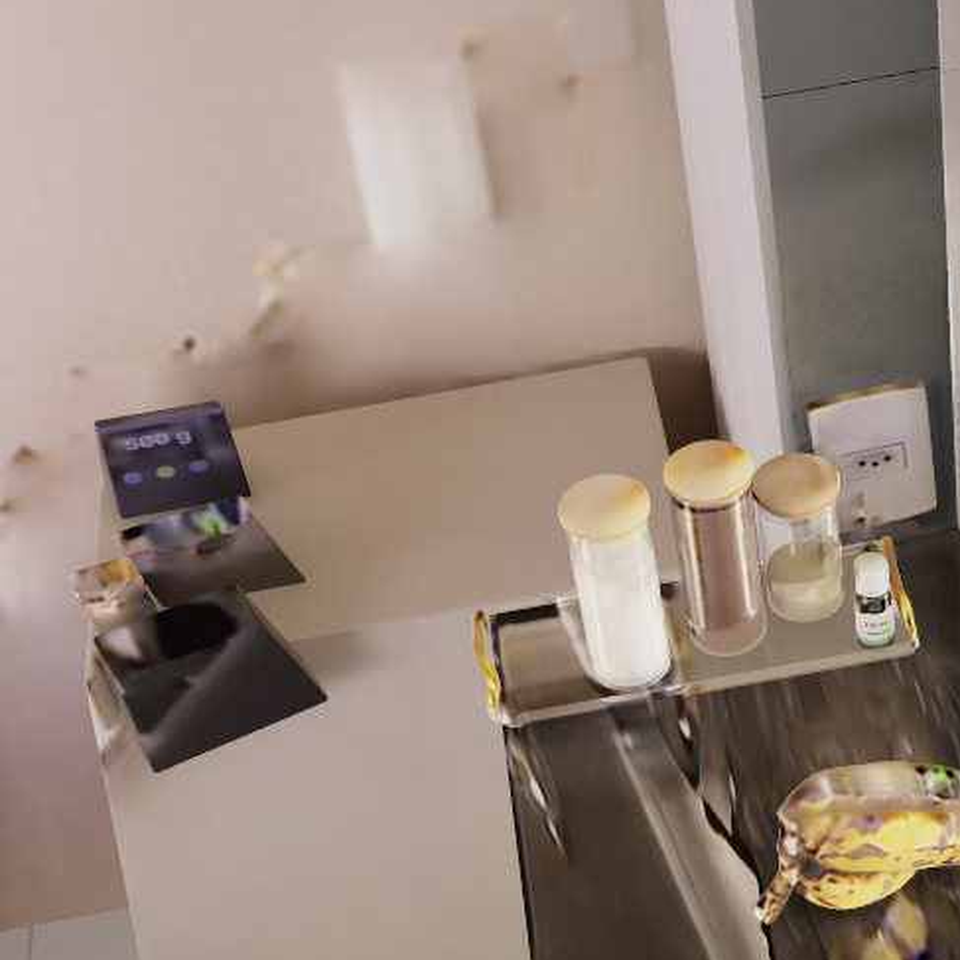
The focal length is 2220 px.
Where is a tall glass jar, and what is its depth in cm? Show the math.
Position in the image: (718, 592)
Opposite edges: (680, 577), (760, 567)
Apparent span = √((760 − 680)² + (577 − 567)²) = 81 px
True span ≈ 5.6 cm
Distance = focal length × true span / apparent span = 2220 × 5.6 / 81 = 153.5 cm
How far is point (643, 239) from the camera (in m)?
2.286
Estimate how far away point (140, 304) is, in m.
2.255
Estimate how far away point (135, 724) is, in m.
2.046
